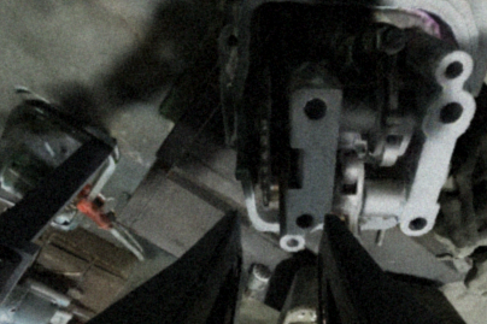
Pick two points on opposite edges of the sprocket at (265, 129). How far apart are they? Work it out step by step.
Real span: about 6.6 cm
Edges: (265, 65), (265, 207)
Span in the image = 207 - 65 = 142 px
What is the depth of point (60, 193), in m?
0.448
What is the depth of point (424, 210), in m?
0.146
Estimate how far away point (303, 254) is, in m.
0.322
